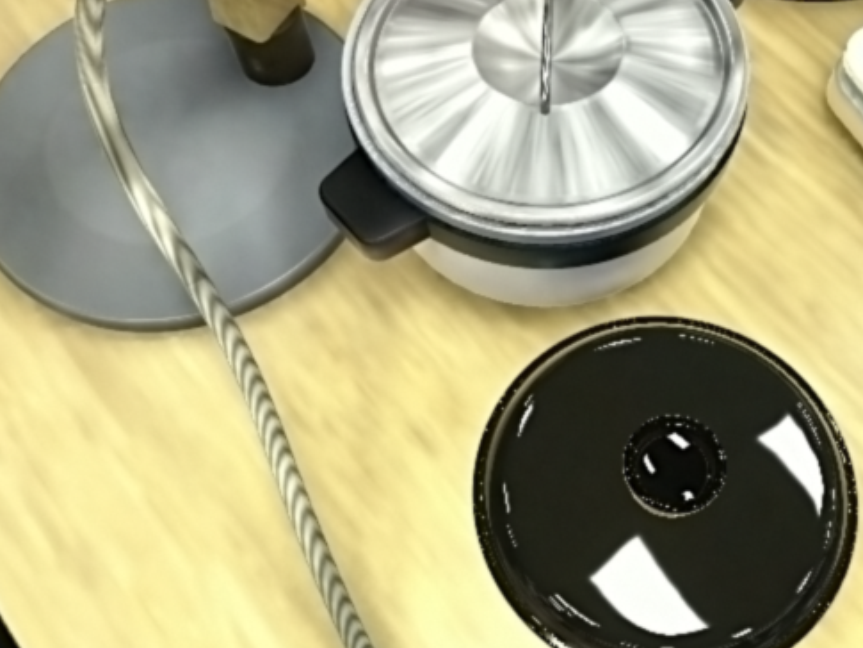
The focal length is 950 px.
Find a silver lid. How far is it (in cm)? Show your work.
Pixel: (513, 41)
Edge pixels: (352, 69), (745, 69)
Span in the image = 745 - 352 = 393 px
True span ≈ 11.7 cm
Distance = focal length * true span / span in the image = 950 * 11.7 / 393 = 28.3 cm
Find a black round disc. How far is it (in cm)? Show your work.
Pixel: (707, 447)
Edge pixels: (528, 364), (802, 639)
Span in the image = sqrt((802 - 528)^2 + (639 - 364)^2) = 388 px
True span ≈ 11.9 cm
Distance = focal length * true span / span in the image = 950 * 11.9 / 388 = 29.1 cm
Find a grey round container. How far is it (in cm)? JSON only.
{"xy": [518, 273], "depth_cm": 29.4}
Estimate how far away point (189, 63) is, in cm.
35.3
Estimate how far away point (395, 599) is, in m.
0.290
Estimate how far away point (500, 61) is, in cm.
28.5
